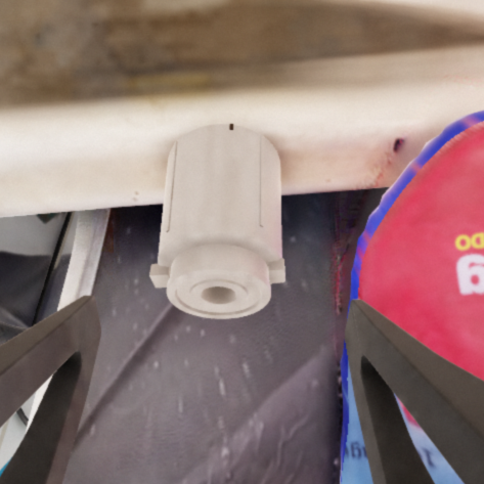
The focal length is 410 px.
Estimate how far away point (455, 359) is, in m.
0.139
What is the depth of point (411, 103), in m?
0.165
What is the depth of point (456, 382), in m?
0.069
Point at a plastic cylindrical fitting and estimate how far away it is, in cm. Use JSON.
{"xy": [231, 215], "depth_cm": 13.3}
